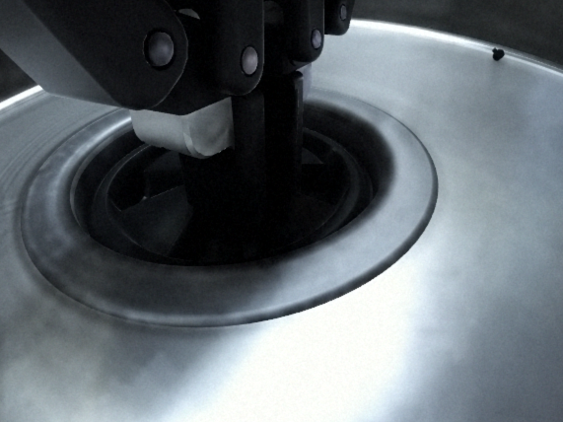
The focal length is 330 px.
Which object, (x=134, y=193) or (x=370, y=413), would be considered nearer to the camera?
(x=370, y=413)

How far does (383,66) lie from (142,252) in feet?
0.481

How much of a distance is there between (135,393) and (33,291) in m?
0.029

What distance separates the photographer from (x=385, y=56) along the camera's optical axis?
170mm

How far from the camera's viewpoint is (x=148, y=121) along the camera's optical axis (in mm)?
54

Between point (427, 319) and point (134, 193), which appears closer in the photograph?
point (427, 319)

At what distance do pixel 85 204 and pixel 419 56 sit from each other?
0.195 m

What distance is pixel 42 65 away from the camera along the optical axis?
3.2cm

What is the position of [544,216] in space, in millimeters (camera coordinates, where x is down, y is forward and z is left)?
(2, 58, -60)

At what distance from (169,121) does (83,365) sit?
0.133ft

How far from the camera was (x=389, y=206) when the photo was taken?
0.063m

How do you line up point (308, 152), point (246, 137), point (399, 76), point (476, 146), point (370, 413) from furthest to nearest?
1. point (399, 76)
2. point (308, 152)
3. point (476, 146)
4. point (246, 137)
5. point (370, 413)

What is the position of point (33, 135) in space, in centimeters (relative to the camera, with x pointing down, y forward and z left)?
(-2.7, 9.2, 9.1)

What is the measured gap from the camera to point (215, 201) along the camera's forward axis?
0.077m

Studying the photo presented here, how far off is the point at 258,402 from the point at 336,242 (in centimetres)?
3.0

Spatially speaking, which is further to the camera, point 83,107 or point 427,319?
point 83,107

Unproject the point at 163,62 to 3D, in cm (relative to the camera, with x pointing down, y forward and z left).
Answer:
(-1.8, 3.5, 1.4)

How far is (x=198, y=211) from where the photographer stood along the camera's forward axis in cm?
8.2

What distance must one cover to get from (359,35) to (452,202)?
0.208 metres

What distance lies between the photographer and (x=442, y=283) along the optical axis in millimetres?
47

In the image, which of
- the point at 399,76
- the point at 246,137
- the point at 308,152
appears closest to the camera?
the point at 246,137

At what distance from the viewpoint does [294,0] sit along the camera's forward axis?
0.195 feet

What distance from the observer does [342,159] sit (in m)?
0.098
